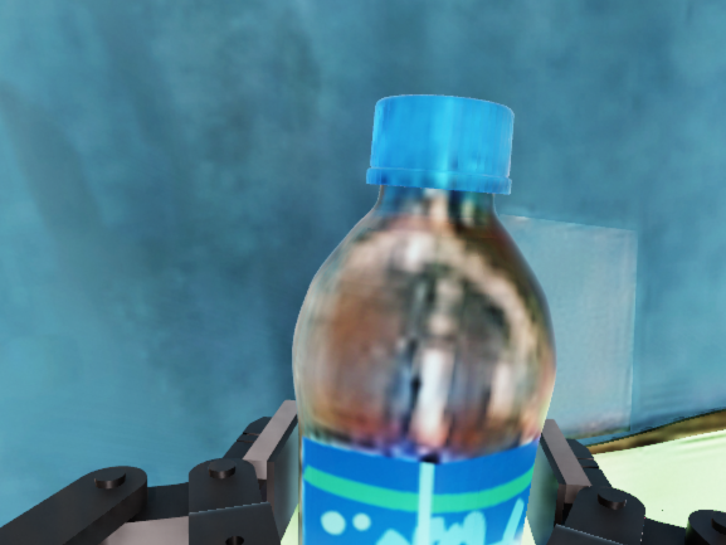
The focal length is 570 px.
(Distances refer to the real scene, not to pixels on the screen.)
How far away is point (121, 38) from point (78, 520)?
143 mm

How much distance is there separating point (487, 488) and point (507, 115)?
0.07 meters

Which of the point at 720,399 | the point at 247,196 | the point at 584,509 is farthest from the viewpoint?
the point at 720,399

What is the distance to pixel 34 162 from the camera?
184mm

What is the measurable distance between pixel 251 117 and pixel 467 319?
4.58 inches

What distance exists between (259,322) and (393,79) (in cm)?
9.2

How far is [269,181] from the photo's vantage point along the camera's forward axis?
0.629 ft

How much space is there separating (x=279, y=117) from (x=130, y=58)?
0.152 ft

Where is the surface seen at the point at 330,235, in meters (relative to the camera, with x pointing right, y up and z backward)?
(-0.011, 0.012, -0.196)

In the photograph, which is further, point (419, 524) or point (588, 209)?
point (588, 209)

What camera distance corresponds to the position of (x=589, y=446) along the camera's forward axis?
21.7cm

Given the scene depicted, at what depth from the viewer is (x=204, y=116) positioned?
0.19m

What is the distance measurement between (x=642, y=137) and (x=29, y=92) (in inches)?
7.87

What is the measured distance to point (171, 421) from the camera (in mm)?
201

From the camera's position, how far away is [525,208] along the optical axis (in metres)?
0.20

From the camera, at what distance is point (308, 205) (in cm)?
19.4

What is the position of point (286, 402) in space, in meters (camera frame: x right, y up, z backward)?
(-0.020, -0.033, -0.147)

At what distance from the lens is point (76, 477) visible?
0.20 meters

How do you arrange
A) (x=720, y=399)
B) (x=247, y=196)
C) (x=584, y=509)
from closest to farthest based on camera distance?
(x=584, y=509), (x=247, y=196), (x=720, y=399)

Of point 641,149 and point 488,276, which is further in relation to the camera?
point 641,149

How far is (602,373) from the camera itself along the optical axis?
0.705 feet

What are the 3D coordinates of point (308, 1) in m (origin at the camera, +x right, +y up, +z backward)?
(-0.016, 0.084, -0.184)

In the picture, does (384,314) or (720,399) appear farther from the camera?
(720,399)
